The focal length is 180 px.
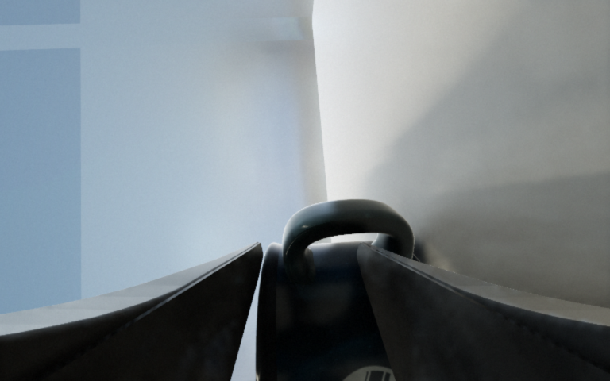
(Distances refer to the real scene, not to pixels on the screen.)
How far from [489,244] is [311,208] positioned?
75 millimetres

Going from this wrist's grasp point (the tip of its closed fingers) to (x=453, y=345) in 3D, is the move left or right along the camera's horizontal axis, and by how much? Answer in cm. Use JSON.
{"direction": "right", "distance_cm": 3.0}

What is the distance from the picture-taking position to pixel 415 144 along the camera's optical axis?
10.8 centimetres

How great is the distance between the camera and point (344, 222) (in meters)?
0.089

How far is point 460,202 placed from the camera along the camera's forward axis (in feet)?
0.267

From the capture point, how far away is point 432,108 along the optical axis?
3.66 inches

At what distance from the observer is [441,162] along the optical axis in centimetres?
9.0

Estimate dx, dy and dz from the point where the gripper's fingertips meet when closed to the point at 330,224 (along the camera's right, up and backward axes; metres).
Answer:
(0.009, 0.016, 0.015)

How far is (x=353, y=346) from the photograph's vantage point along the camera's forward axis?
83 millimetres

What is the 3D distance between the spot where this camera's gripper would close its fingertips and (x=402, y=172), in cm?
7.9

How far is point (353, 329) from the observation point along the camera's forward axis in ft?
0.280

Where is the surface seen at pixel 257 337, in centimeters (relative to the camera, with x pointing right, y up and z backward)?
(-2.1, -6.5, -8.1)

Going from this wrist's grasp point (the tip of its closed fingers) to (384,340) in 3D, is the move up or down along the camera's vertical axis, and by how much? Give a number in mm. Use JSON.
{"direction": "down", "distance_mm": 28}

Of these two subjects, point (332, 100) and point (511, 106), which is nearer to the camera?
point (511, 106)

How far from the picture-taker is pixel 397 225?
92 millimetres

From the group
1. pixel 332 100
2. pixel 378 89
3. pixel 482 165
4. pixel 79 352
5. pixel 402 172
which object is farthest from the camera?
pixel 332 100

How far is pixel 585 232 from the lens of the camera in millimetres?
46

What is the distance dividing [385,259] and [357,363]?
0.171ft

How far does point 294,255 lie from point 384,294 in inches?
1.69

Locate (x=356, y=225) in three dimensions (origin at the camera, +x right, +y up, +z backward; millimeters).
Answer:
(25, -17, -90)

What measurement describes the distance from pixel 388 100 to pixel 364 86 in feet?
0.169

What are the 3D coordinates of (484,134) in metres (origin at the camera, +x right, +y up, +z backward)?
(0.067, 0.021, -0.069)

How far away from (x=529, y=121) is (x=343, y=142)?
210mm

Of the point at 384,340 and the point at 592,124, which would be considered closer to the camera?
the point at 592,124

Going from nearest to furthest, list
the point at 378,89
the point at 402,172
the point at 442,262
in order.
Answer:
the point at 442,262
the point at 402,172
the point at 378,89

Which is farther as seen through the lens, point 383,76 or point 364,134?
point 364,134
